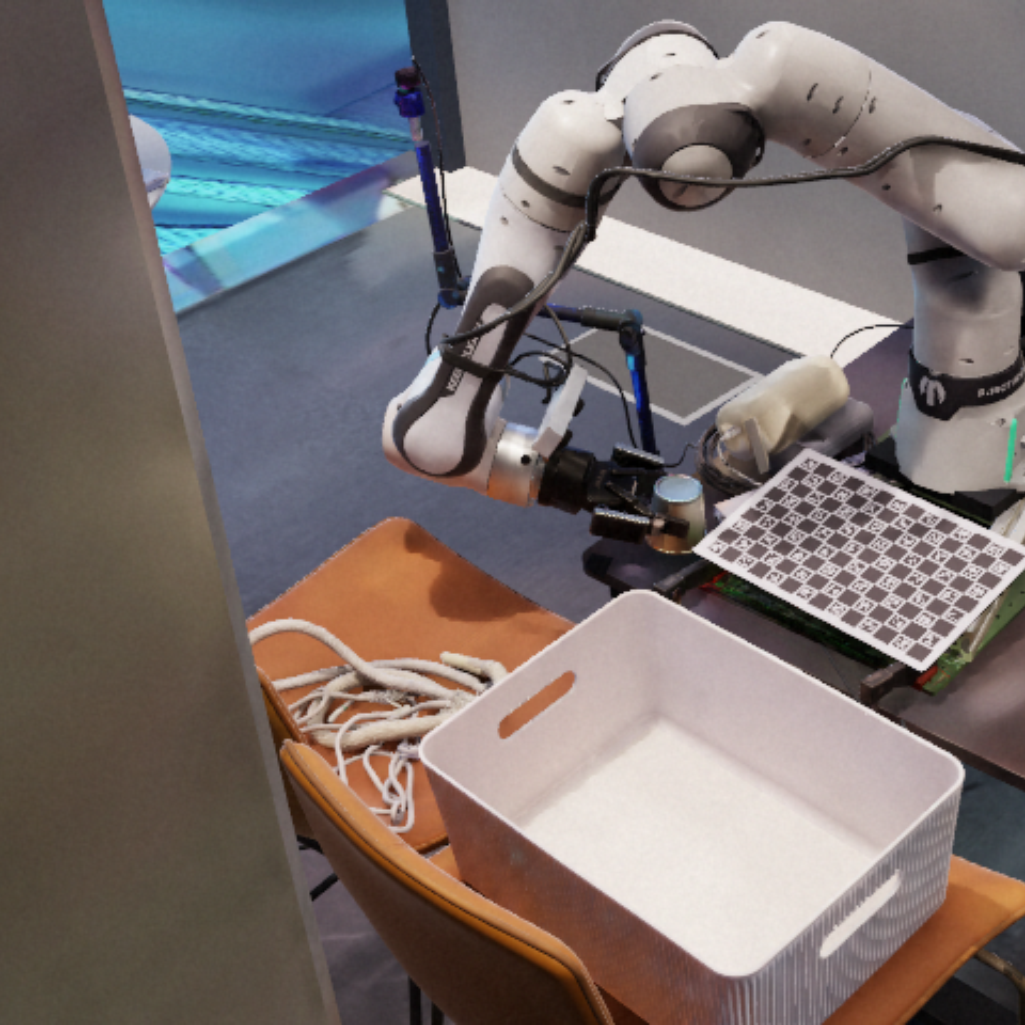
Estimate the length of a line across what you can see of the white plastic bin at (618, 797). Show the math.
Real size ≈ 42.5 cm
Edge pixels: (469, 704), (901, 945)
Apparent size = √((901 − 469)² + (945 − 704)²) = 495 px
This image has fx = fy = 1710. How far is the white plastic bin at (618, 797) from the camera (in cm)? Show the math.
Distance from the camera = focal length × real size ÷ apparent size = 1710 × 42.5 ÷ 495 = 146.8 cm
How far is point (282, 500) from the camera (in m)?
3.45
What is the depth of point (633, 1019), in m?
1.46
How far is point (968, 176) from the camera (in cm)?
163.2
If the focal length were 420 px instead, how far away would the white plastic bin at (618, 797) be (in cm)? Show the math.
Distance from the camera = focal length × real size ÷ apparent size = 420 × 42.5 ÷ 495 = 36.1 cm
